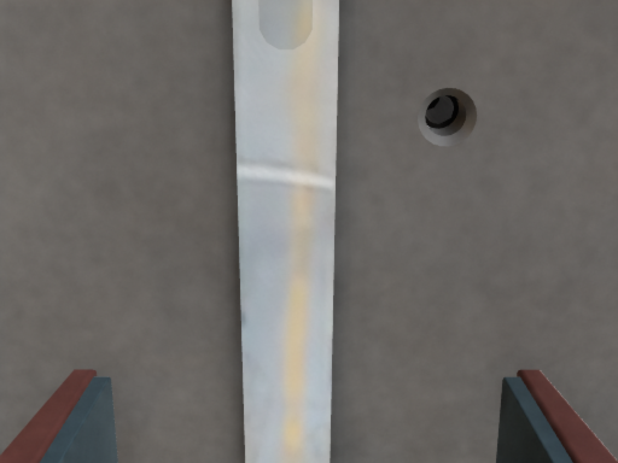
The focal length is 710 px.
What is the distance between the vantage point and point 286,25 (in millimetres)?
143

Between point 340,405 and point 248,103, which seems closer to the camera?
point 248,103

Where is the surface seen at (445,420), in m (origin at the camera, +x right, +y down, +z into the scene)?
(0.035, 0.048, 0.180)

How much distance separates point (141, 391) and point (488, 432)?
0.290ft

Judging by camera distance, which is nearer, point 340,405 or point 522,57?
point 522,57

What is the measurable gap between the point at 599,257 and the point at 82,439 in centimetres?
11.9

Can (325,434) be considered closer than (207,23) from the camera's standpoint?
No

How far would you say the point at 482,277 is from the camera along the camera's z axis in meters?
0.166

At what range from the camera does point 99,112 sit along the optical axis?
0.500ft

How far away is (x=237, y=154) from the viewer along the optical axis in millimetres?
153

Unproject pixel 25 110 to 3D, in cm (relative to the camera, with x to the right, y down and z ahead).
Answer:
(-6.1, -2.6, 15.2)

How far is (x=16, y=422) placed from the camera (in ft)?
0.588

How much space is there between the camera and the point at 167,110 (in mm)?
152

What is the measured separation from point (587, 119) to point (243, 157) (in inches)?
2.95

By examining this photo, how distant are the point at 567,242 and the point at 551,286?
0.011 metres

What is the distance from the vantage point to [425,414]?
7.04 inches

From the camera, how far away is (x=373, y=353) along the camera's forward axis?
0.567ft
